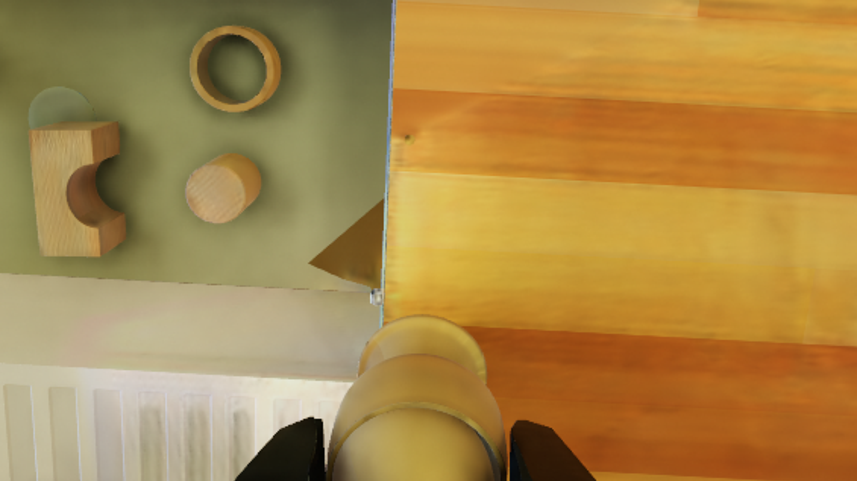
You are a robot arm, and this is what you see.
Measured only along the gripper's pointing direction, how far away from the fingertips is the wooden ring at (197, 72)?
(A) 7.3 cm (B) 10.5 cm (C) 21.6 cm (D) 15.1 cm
(D)
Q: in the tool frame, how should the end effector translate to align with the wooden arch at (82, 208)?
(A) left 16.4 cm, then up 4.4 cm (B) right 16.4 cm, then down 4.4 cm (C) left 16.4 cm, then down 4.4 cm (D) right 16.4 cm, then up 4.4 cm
(A)
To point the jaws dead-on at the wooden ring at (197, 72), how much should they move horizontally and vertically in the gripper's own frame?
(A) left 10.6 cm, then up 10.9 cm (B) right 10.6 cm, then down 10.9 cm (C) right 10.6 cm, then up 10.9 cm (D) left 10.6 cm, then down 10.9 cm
(A)
